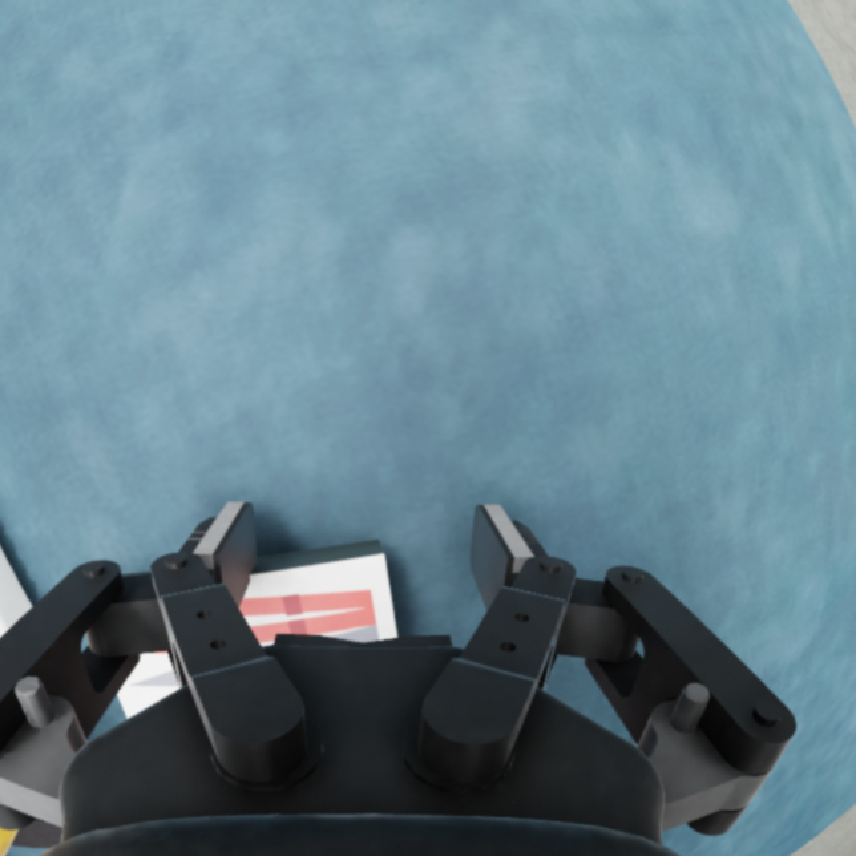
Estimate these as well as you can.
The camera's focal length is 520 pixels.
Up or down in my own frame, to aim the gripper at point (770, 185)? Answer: up
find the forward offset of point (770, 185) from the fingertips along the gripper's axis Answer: ~29 mm
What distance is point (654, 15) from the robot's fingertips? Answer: ~236 mm
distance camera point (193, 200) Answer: ~140 mm
